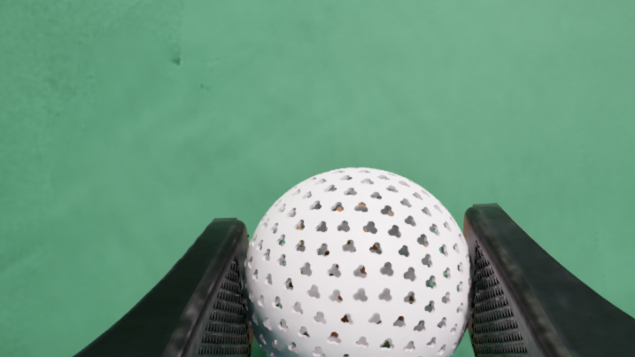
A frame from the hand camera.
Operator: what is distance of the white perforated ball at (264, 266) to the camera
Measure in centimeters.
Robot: 10
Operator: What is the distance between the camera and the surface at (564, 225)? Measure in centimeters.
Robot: 19
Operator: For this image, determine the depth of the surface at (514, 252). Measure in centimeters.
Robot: 10
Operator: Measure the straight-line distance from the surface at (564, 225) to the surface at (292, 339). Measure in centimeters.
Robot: 12
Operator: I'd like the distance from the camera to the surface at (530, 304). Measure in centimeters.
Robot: 9
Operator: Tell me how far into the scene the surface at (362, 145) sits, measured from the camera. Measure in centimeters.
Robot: 20
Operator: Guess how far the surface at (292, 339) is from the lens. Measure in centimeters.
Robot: 10
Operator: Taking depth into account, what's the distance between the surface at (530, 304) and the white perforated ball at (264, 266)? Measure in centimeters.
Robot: 4
